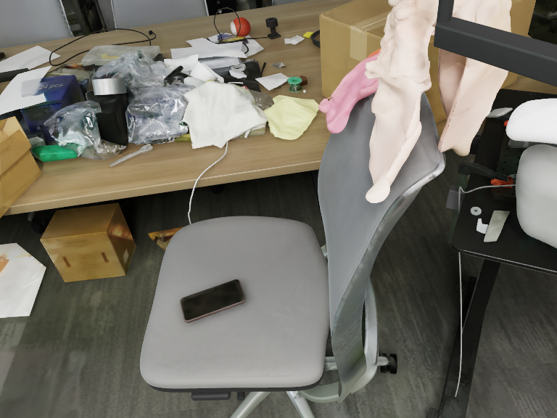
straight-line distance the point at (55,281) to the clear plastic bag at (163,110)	3 feet
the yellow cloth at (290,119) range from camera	5 feet
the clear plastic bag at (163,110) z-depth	5 feet
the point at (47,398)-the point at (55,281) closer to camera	the point at (47,398)
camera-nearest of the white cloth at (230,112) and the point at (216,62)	the white cloth at (230,112)
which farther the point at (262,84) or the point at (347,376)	the point at (262,84)
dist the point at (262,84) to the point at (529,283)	4 feet
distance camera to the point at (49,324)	6 feet
